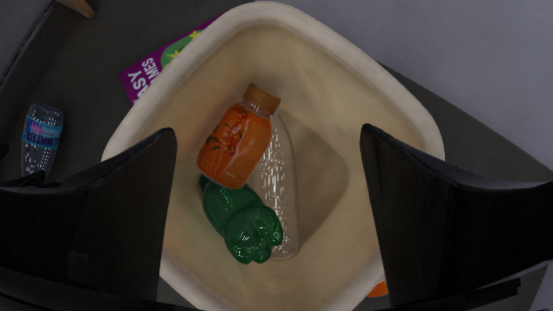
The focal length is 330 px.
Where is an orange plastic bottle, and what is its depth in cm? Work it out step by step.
Position in the image: (243, 151)
Opposite edges: (213, 181), (261, 103)
Size in the image = sqrt((261 - 213)^2 + (181 - 103)^2) = 92 px
Physical size ≈ 10.1 cm
Distance = focal length * physical size / size in the image = 330 * 10.1 / 92 = 36.2 cm
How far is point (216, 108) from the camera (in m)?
0.355
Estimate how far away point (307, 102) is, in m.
0.384
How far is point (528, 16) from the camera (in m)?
0.253
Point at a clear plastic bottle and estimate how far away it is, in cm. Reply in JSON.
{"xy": [38, 143], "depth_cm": 41.8}
